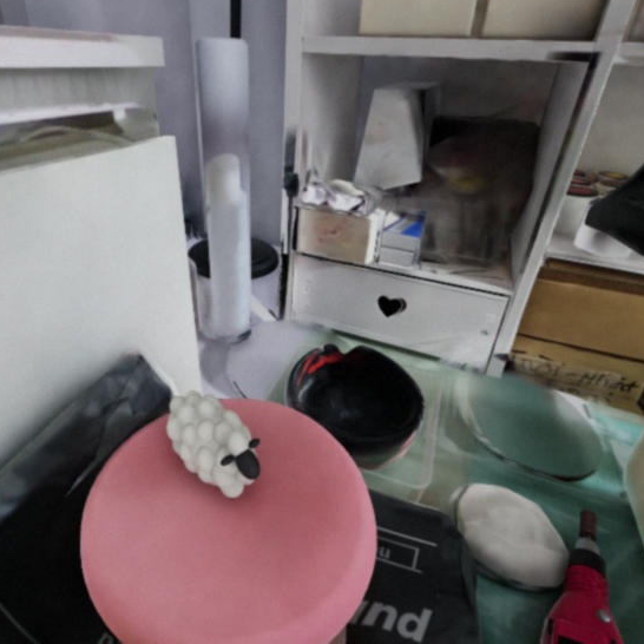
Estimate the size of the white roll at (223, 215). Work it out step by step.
Physical size ≈ 25.4 cm
Opposite edges: (222, 37), (225, 342)
Size in pixels = √((225 − 222)² + (342 − 37)²) = 305 px
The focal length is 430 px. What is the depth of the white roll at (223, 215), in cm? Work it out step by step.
Distance = focal length × physical size / size in pixels = 430 × 25.4 / 305 = 35.8 cm
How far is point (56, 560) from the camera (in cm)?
20.4
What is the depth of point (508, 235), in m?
0.397
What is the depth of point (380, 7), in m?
0.316
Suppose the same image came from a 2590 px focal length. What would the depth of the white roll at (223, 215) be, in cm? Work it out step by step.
Distance = focal length × physical size / size in pixels = 2590 × 25.4 / 305 = 215.7 cm
